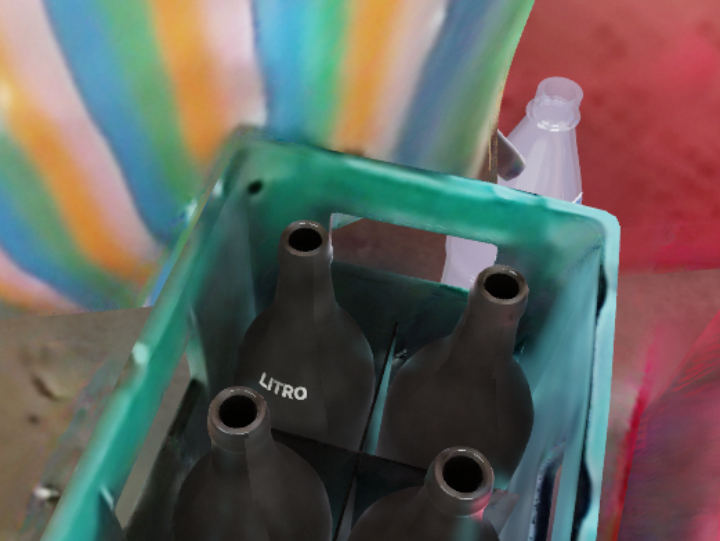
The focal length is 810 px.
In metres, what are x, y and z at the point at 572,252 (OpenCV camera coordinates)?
(0.110, -0.009, 0.433)

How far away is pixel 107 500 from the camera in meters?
0.334

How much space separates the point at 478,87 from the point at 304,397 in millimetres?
200

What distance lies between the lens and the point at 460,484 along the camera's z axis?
35.7 centimetres

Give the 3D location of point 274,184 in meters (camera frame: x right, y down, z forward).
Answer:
(-0.048, -0.047, 0.454)

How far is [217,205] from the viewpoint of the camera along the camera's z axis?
407 millimetres

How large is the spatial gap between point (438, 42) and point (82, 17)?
14.4 cm

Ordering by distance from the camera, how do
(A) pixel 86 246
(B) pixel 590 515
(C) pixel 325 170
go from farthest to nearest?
(A) pixel 86 246
(C) pixel 325 170
(B) pixel 590 515

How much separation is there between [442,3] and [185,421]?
0.248 meters

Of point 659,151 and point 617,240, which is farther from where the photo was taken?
point 659,151

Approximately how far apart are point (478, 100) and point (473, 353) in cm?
12.8

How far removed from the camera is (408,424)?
1.543 ft

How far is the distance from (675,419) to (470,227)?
24.6 centimetres

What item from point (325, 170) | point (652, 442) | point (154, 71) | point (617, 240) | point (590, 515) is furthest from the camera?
point (652, 442)

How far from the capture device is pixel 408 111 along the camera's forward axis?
38.6 cm

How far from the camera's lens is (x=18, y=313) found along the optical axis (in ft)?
1.704

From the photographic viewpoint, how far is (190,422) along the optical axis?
0.433 metres

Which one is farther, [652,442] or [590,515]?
[652,442]

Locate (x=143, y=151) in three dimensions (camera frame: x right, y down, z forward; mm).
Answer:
(-117, -63, 431)

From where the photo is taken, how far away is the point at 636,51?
690 millimetres

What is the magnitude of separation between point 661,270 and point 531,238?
391mm

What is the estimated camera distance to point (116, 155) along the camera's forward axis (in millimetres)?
426
